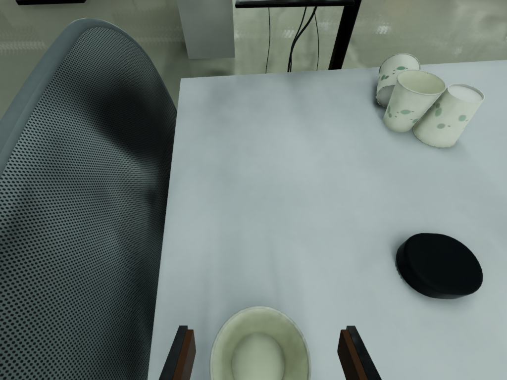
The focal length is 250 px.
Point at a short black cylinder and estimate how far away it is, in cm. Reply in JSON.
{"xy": [418, 255], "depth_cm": 28.6}
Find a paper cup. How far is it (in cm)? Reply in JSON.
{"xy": [436, 130], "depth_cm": 41.3}
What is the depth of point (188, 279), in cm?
29.7
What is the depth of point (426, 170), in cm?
39.9
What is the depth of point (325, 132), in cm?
45.2
